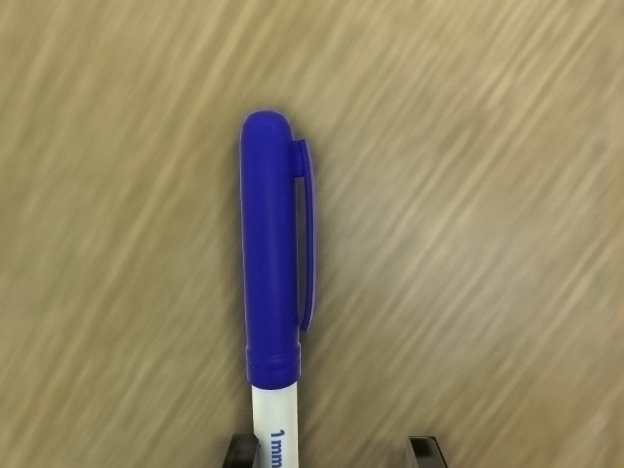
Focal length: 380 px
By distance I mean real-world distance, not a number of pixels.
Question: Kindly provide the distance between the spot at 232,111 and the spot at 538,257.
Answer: About 0.085 metres.

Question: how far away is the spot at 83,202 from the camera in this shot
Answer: About 0.096 metres.

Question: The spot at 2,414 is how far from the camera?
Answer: About 0.105 metres.

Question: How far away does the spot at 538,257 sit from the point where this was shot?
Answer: About 0.096 metres.

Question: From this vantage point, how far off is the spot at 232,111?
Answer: About 0.092 metres.

